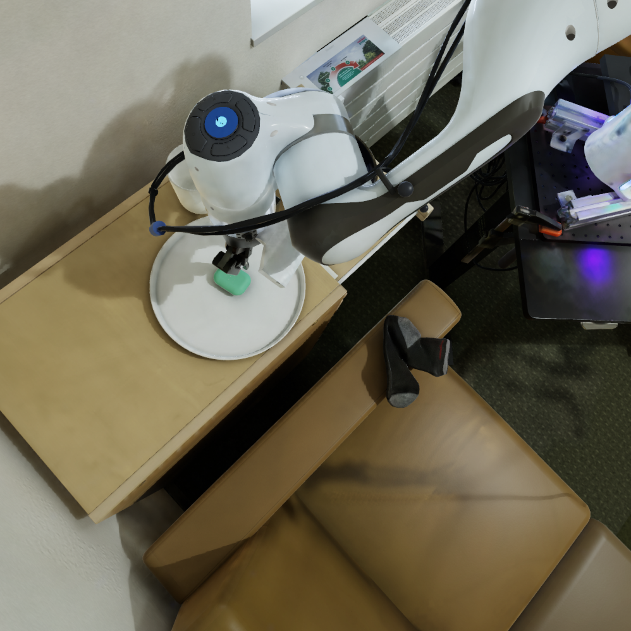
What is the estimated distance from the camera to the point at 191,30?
75.2cm

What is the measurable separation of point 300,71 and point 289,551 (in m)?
1.027

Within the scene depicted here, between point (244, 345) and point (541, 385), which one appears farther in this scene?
point (541, 385)

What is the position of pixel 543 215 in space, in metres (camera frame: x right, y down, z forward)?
(0.428, -0.187, 0.841)

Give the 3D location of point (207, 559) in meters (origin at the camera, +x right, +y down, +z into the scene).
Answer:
(-0.172, 0.389, 0.706)

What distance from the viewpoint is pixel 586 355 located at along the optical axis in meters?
1.623

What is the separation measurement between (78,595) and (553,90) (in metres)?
1.238

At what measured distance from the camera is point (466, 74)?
0.378 metres

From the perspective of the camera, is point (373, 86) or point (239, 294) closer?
point (239, 294)

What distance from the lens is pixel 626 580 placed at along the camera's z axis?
0.999 meters

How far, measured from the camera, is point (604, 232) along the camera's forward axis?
88.2cm

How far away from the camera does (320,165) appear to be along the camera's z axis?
0.428m

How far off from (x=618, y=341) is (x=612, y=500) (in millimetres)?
559

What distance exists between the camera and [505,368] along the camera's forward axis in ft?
5.164

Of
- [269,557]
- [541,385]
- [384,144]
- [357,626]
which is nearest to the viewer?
[269,557]

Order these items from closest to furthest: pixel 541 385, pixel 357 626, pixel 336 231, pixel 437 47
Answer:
pixel 336 231 → pixel 357 626 → pixel 437 47 → pixel 541 385

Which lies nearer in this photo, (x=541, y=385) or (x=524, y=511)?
(x=524, y=511)

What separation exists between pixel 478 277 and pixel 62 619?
1.531m

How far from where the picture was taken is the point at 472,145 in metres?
0.377

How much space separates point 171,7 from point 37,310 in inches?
20.66

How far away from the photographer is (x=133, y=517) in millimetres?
896

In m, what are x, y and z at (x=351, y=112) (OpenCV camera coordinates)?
(0.097, -0.542, 1.194)

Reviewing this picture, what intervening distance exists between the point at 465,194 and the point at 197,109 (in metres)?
1.525
